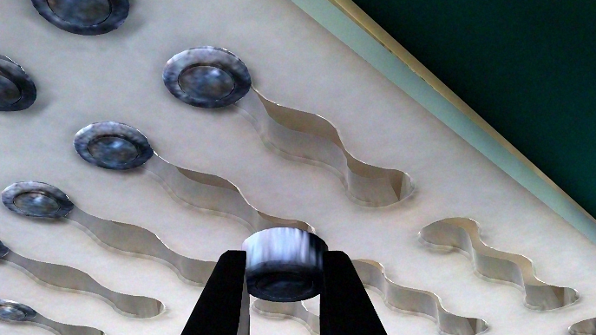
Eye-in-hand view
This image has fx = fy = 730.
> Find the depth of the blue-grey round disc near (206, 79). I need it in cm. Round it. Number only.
10
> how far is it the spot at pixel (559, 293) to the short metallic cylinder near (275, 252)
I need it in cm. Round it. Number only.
10
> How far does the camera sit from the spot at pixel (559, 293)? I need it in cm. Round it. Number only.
17
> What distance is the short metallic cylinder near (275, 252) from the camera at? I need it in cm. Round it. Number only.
10
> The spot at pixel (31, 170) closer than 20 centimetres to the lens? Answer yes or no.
yes
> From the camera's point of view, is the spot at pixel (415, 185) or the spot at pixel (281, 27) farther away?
spot at pixel (415, 185)
